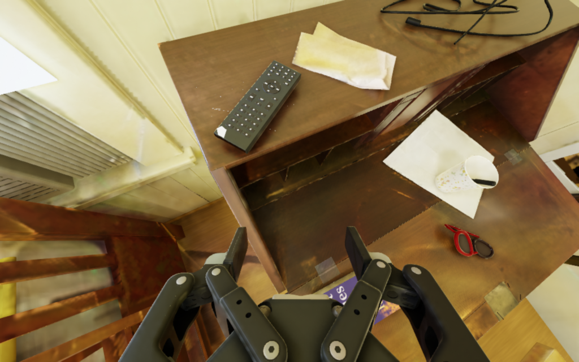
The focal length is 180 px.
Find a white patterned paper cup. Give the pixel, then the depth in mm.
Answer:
(461, 175), 468 mm

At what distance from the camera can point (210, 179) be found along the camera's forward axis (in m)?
0.956

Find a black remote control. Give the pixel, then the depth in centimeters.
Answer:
(249, 122), 25.2 centimeters

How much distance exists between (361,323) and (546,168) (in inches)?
39.54

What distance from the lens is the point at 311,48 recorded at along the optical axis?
13.27 inches

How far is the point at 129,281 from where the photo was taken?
0.642 metres

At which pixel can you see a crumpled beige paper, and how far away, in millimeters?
(338, 54), 335 millimeters

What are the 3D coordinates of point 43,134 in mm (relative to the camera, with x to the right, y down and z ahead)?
(-554, -105, 411)

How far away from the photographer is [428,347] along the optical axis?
89 mm

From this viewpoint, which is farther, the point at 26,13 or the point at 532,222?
the point at 532,222

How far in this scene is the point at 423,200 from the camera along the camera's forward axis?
53.7 cm

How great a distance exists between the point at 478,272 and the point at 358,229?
0.347 meters

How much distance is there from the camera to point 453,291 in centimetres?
47.5

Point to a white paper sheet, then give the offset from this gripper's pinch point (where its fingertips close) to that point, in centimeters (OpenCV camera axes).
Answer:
[417, 150], offset (40.4, -14.1, 41.5)

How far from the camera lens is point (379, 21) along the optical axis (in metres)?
0.384

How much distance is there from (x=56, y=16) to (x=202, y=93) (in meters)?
0.221

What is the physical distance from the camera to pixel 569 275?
1.035 meters

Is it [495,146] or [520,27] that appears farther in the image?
[495,146]

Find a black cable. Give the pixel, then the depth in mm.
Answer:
[416,22], 379 mm

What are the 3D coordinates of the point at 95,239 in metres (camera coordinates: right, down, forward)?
(-0.655, 0.197, 0.616)

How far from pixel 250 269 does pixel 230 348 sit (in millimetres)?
1230

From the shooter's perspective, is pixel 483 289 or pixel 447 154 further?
pixel 447 154
